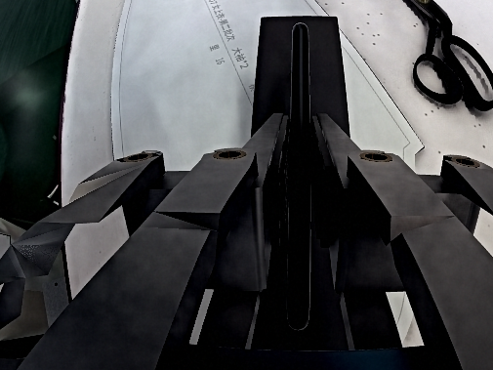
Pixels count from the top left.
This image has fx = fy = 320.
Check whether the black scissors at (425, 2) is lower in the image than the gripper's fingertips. No.
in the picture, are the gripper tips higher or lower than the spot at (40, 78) Lower.
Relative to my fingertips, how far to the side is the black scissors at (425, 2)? 140 millimetres to the right.
